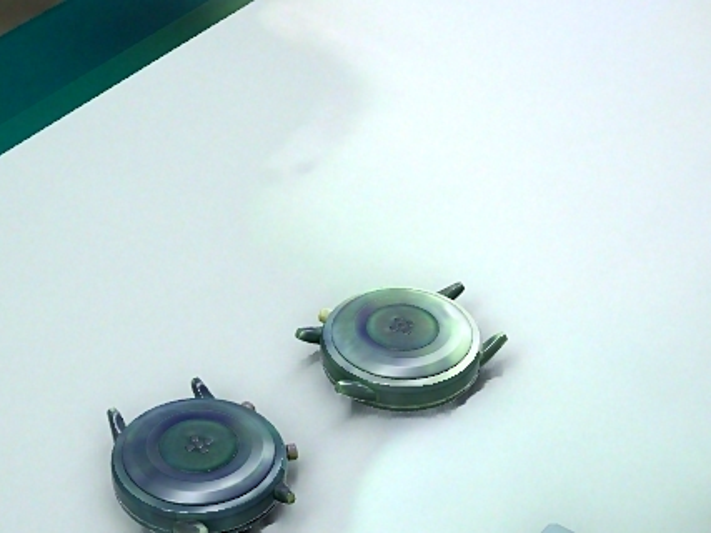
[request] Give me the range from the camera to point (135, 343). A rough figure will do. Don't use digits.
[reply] Sixty-three centimetres.
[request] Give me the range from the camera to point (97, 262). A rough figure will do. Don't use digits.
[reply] Sixty-six centimetres.
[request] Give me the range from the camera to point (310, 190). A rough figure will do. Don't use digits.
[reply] Seventy centimetres.
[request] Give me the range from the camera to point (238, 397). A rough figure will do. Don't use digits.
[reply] Sixty-one centimetres.
